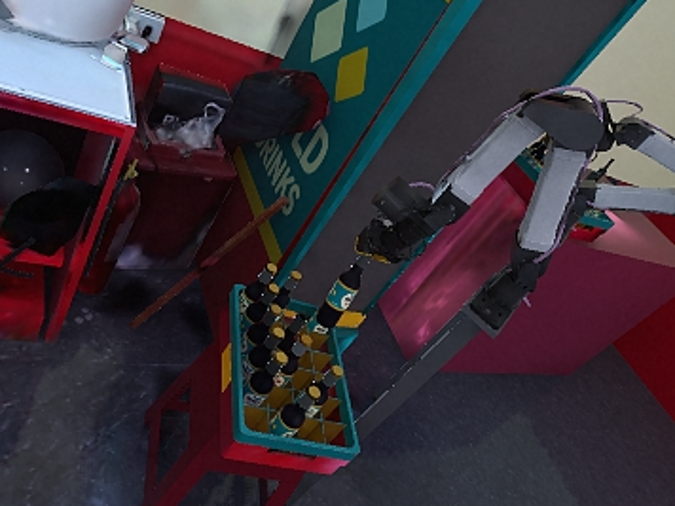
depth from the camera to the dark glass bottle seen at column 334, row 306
About 127 cm
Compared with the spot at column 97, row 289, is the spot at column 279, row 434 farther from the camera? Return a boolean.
False
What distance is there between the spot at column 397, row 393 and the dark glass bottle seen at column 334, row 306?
About 26 cm
